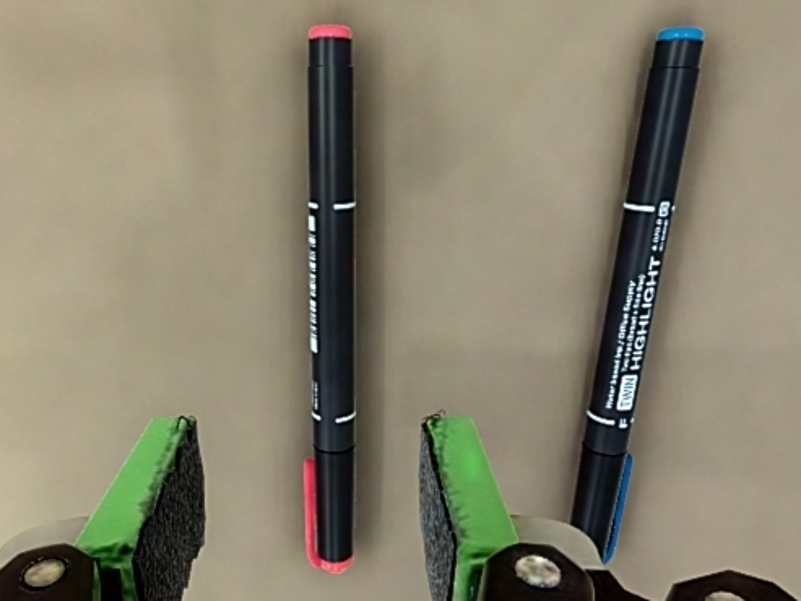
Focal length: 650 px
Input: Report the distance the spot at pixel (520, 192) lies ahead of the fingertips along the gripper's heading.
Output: 4.8 cm.
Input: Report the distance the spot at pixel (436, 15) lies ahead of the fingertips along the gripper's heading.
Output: 4.8 cm.
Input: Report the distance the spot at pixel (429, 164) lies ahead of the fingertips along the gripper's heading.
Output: 4.8 cm.
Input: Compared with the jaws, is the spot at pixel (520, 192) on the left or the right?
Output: Right.
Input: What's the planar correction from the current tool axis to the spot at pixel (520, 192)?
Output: Right: 4.6 cm, up: 4.3 cm.
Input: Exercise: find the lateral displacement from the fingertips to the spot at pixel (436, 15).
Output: Right: 2.5 cm.
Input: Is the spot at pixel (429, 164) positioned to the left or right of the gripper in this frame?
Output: Right.
